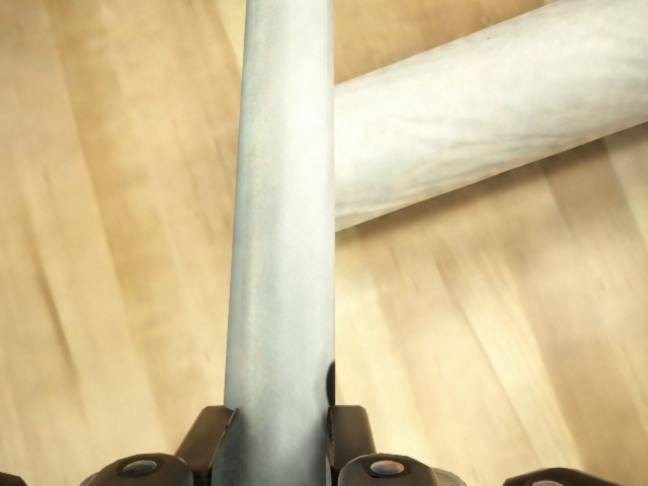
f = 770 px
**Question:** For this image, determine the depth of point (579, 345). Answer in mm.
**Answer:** Around 298 mm.

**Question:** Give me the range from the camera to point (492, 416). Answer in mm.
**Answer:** Around 299 mm.

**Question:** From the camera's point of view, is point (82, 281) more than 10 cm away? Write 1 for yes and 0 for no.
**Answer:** 1

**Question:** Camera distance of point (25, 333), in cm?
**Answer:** Around 33.6 cm.

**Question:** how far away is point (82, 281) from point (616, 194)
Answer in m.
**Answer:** Around 0.226 m.

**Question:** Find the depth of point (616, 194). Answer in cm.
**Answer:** Around 30.4 cm.

